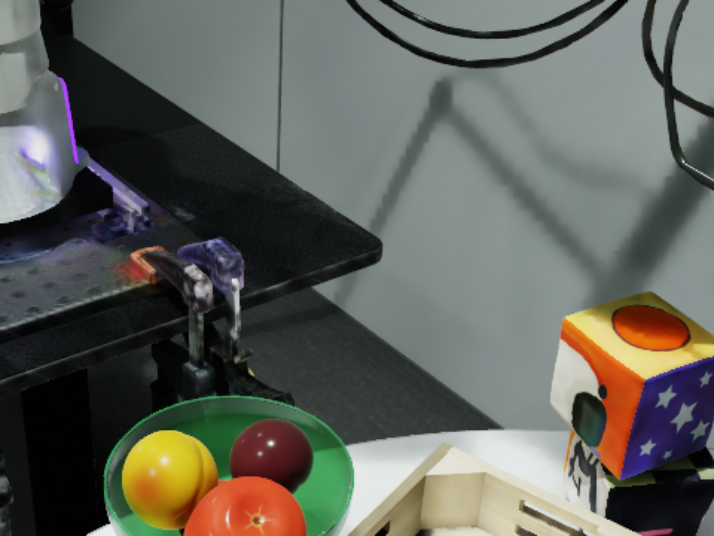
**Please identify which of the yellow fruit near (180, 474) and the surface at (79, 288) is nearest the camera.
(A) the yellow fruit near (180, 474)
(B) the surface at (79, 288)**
(A)

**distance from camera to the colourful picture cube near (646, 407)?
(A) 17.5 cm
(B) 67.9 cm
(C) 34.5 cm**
(B)

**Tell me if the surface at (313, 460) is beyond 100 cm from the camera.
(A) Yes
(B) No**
(B)

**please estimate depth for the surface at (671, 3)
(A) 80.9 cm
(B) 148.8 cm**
(B)

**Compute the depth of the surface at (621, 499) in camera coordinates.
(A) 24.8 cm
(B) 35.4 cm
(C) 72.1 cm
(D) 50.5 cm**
(C)

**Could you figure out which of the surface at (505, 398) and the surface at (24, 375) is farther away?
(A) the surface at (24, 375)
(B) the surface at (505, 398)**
(B)

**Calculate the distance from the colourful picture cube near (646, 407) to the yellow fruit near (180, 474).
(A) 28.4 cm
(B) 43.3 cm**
(A)

